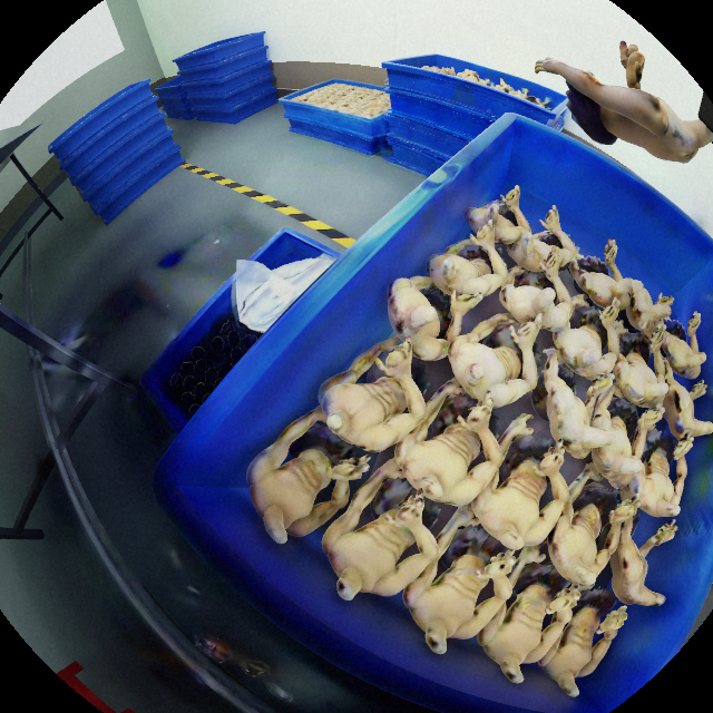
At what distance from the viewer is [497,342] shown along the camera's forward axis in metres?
0.28

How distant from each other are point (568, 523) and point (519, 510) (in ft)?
0.17

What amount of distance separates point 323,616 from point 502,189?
59.1cm

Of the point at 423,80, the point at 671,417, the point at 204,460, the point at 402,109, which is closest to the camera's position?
the point at 204,460

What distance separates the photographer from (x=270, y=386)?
0.652ft

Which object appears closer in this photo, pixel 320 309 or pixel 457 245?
pixel 320 309

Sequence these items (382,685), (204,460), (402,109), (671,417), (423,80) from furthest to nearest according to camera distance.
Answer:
1. (402,109)
2. (423,80)
3. (671,417)
4. (204,460)
5. (382,685)

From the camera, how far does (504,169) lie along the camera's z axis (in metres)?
0.39

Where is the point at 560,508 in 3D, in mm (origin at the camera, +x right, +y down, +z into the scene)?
(166, 124, 184)

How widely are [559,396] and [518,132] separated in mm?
430

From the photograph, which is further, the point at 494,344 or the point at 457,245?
the point at 457,245

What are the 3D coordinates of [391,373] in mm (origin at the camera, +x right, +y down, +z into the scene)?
(28, 14, 236)

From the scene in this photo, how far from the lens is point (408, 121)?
935mm

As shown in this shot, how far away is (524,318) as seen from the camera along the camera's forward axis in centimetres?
25.6

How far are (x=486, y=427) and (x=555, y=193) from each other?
444 millimetres

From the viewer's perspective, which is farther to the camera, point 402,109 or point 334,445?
point 402,109

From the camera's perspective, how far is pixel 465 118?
79.2 centimetres

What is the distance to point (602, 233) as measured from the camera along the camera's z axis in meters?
0.37

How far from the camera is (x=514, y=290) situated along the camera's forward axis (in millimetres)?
263

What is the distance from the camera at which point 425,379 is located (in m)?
0.26

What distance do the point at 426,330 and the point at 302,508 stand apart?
0.17 m

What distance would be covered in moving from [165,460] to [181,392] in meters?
0.72

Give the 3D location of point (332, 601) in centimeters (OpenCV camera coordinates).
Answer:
(-1.5, 15.6, 14.8)
